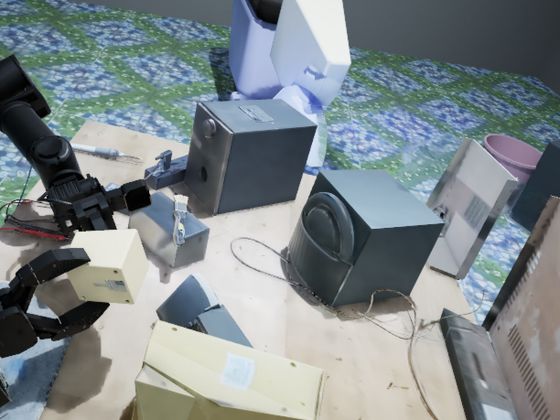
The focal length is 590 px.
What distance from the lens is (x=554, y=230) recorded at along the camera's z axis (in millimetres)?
1117

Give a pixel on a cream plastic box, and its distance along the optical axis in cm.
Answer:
[95, 281], 86.3 cm

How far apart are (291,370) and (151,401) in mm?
204

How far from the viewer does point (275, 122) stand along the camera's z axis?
4.556ft

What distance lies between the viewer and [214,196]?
1.385 m

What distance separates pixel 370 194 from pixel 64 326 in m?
0.664

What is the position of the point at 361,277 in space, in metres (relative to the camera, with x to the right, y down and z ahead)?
(0.169, 0.140, 1.219)

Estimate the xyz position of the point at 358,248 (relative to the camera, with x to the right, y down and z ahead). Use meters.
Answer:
(0.155, 0.076, 1.169)

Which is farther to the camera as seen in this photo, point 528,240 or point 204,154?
point 204,154

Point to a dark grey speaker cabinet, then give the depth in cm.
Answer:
(261,147), 136.7 cm

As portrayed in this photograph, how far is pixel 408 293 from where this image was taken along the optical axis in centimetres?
133.0

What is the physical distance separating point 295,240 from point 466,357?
16.94 inches

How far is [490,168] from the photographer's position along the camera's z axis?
138.6cm

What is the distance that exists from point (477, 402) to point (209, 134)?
2.552 ft

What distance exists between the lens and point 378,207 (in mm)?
1212

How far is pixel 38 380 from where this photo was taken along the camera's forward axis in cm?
91.9

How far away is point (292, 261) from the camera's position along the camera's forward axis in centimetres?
133.2

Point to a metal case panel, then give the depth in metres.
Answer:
(461, 192), 1.510 metres

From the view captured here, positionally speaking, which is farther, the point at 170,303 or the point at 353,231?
the point at 353,231

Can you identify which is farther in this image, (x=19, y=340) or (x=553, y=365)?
(x=553, y=365)
